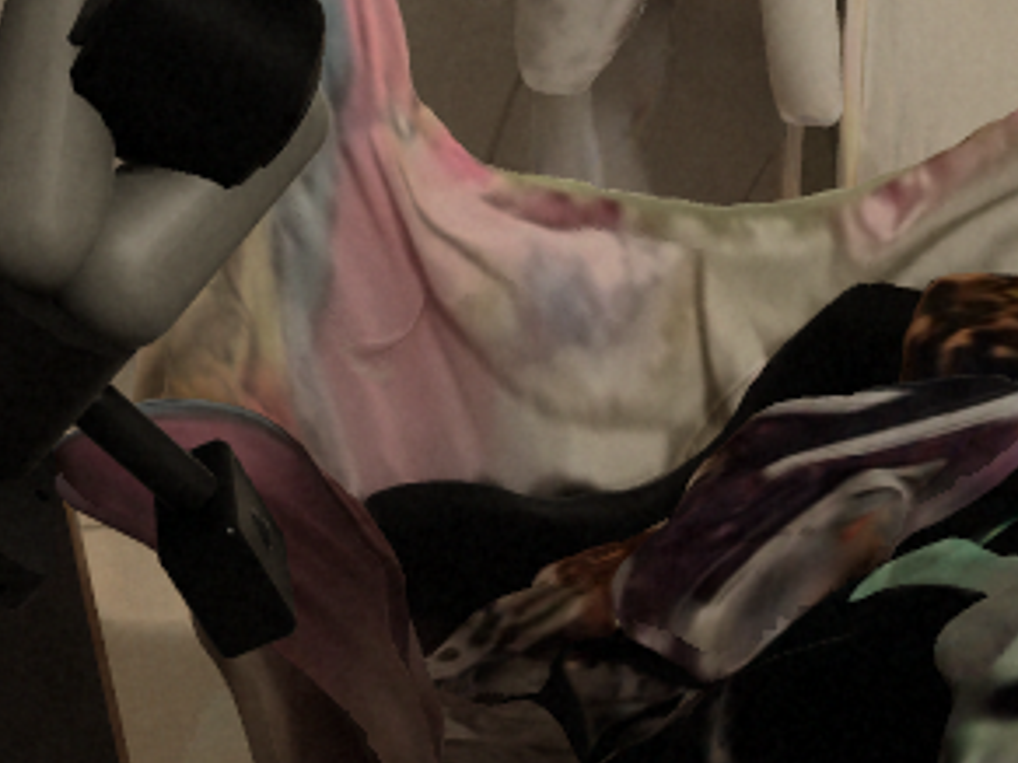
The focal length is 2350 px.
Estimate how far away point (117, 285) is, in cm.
54.4
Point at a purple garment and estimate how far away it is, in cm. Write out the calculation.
Pixel: (778, 554)
Edges: (623, 631), (980, 374)
Apparent size = sqrt((980 - 623)^2 + (631 - 374)^2) = 440 px
Real size: about 19.9 cm
Distance from the camera = focal length * real size / apparent size = 2350 * 19.9 / 440 = 106.3 cm
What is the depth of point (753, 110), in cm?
168.3
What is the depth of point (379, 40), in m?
1.207
